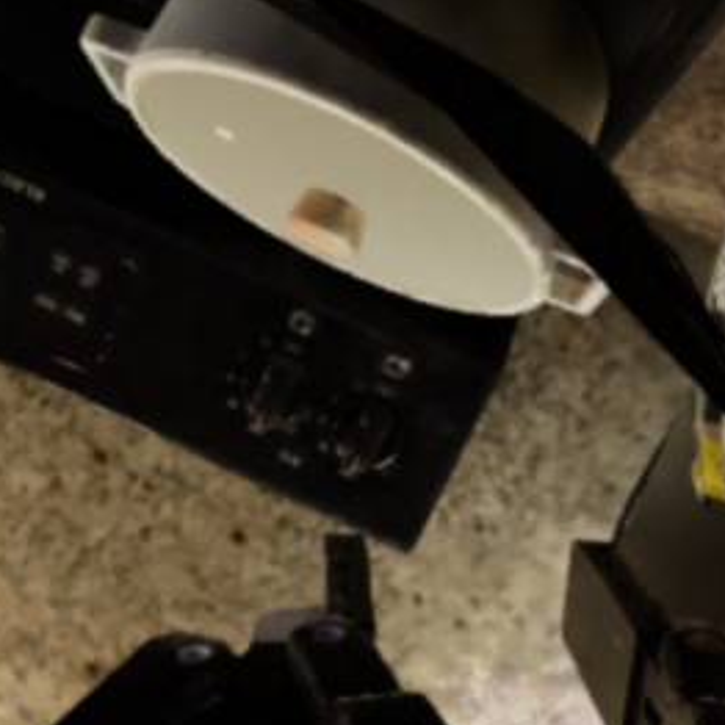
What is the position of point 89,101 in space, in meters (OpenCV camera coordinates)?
(-0.198, -0.184, 0.671)

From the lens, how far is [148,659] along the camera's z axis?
0.366 ft

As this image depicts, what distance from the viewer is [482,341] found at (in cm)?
64.4

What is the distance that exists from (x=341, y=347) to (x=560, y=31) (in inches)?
10.73

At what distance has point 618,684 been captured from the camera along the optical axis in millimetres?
137

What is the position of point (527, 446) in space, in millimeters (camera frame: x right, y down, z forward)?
(138, 75, 753)

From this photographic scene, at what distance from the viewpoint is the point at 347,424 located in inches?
24.73

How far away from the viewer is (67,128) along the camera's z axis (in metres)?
0.673

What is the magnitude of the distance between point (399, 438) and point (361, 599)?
0.492m

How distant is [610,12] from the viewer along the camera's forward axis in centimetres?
45.9

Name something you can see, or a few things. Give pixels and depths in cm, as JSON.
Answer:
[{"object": "stove knob", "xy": [358, 444], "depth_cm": 61.2}, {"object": "pot lid", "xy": [355, 200], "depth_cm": 47.7}]

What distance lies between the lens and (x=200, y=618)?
2.363 ft

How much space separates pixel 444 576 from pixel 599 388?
206mm

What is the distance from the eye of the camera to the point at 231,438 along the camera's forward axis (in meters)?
0.648
